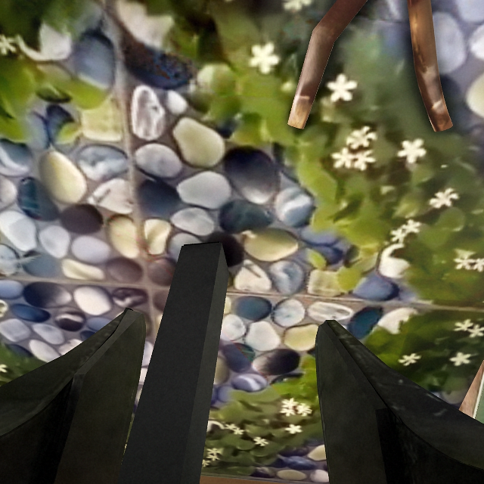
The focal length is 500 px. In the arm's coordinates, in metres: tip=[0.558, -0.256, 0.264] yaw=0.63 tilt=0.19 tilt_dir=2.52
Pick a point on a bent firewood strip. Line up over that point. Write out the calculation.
Bent firewood strip: at (317, 50)
Spot straight below the gripper: (265, 28)
Gap right in the image ~ 0.040 m
Gap up in the image ~ -0.011 m
Image right, in the arm's axes = (cos(yaw), sin(yaw)) = (cos(0.63), sin(0.63)) = (0.808, 0.589)
Image up, in the arm's axes = (-sin(yaw), cos(yaw)) = (-0.589, 0.808)
Move = gap right * image right + gap up * image up = 0.040 * (0.808, 0.589) + (-0.011) * (-0.589, 0.808) = (0.039, 0.015) m
New position = tip + move = (0.558, -0.256) + (0.039, 0.015) = (0.597, -0.241) m
Distance to move = sqrt(0.039**2 + 0.015**2) = 0.042 m
Already lined up (within 0.02 m)? 0.042 >= 0.02, so no
